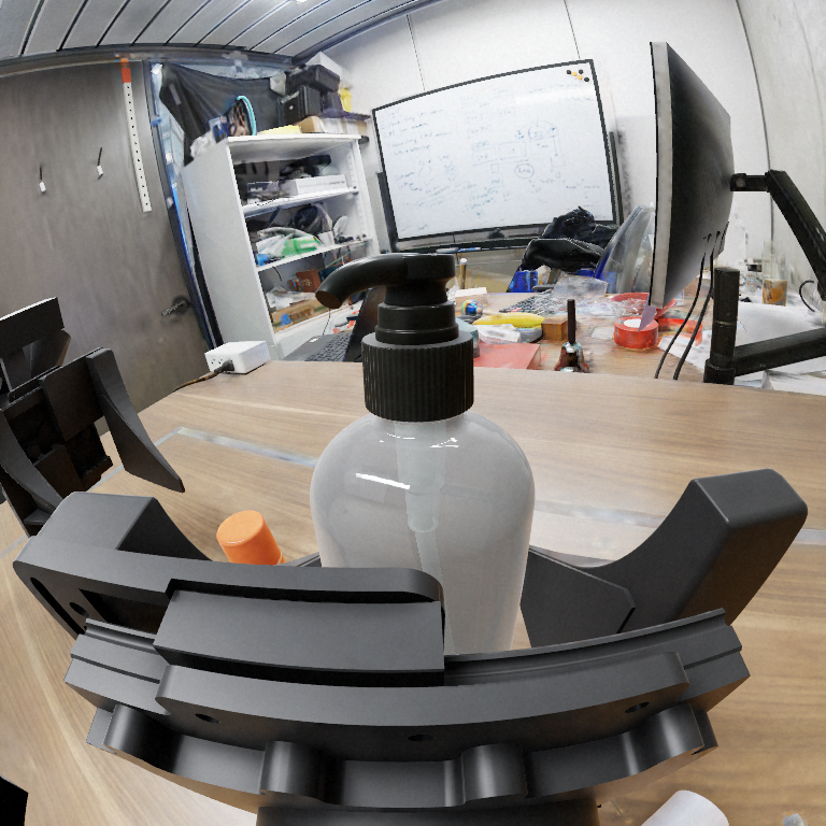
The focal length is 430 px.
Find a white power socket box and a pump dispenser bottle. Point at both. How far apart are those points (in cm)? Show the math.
White power socket box: pixel (237, 352), depth ≈ 77.2 cm
Pump dispenser bottle: pixel (478, 498), depth ≈ 10.1 cm
Difference across the image ≈ 38.3 cm
Depth difference = 77.2 − 10.1 = 67.1 cm
Straight-line distance = √(difference across the image² + depth difference²) = √(38.3² + 67.1²) = 77.3 cm
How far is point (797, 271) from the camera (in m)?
1.131
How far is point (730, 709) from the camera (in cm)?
13.8
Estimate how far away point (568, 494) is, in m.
0.327
